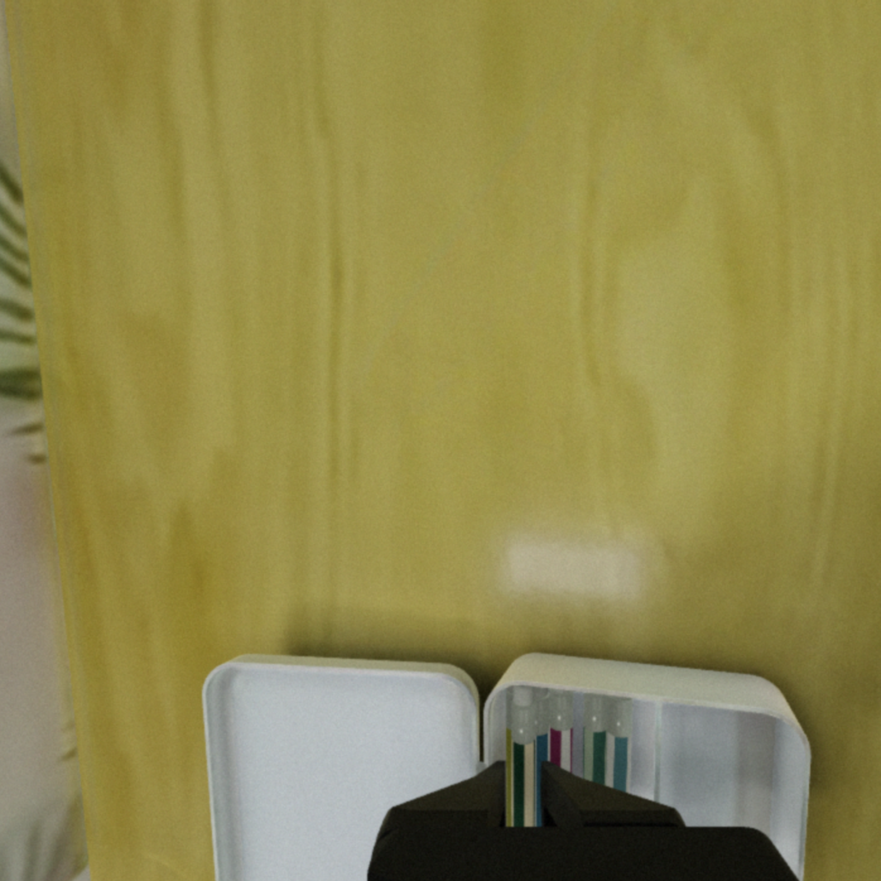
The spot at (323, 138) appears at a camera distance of 18.8 centimeters.
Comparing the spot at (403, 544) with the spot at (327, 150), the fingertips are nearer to the spot at (403, 544).
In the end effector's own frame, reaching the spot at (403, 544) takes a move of 4.1 centimeters left, 7.0 centimeters up and 2.4 centimeters forward.
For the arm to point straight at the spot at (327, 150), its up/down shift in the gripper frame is 20.1 centimeters up.
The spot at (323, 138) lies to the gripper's left.
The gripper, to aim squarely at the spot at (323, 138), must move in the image up.
